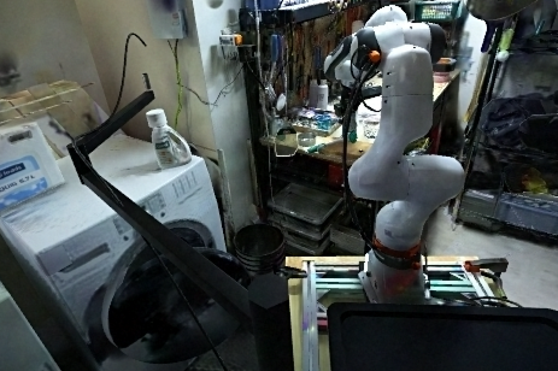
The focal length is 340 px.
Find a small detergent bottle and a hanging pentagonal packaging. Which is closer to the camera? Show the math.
Small detergent bottle: pixel (176, 158), depth: about 133.3 cm
Hanging pentagonal packaging: pixel (289, 140), depth: about 152.1 cm
Depths: 133.3 < 152.1
Closer: small detergent bottle
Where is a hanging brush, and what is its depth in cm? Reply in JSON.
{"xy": [280, 105], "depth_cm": 144.1}
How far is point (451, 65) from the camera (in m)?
2.026
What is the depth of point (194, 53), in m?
1.333
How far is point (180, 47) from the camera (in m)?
1.369
